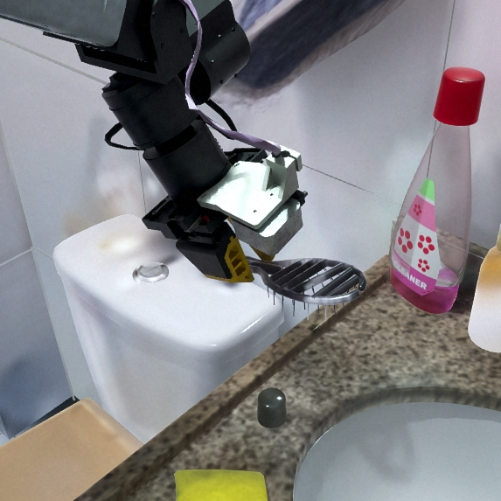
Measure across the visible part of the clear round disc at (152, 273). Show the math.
True size ≈ 5.3 cm
Endpoints: (132, 273), (168, 273)
Size in pixels = 168 - 132 = 36 px
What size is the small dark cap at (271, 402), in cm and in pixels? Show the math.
True size ≈ 3.3 cm
Endpoints: (271, 387), (271, 428)
Size in pixels = 428 - 387 = 41 px
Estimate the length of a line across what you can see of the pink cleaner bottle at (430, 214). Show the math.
True size ≈ 6.9 cm
Endpoints: (400, 209), (471, 223)
Size in pixels = √((471 - 400)² + (223 - 209)²) = 72 px
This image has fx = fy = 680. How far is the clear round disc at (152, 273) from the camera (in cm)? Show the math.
Depth = focal length · true size / size in pixels = 680 · 5.3 / 36 = 100.1 cm
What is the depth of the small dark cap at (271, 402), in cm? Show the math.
Depth = focal length · true size / size in pixels = 680 · 3.3 / 41 = 54.7 cm
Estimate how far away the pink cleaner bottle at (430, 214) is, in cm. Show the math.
Depth = focal length · true size / size in pixels = 680 · 6.9 / 72 = 65.2 cm
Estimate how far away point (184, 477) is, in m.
0.510
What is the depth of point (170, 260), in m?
1.027
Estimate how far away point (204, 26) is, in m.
0.528
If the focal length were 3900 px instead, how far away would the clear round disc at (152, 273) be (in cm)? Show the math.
Depth = focal length · true size / size in pixels = 3900 · 5.3 / 36 = 574.2 cm
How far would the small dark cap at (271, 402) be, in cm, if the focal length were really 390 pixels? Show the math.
Depth = focal length · true size / size in pixels = 390 · 3.3 / 41 = 31.4 cm
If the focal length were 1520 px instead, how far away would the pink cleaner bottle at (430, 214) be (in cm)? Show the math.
Depth = focal length · true size / size in pixels = 1520 · 6.9 / 72 = 145.7 cm
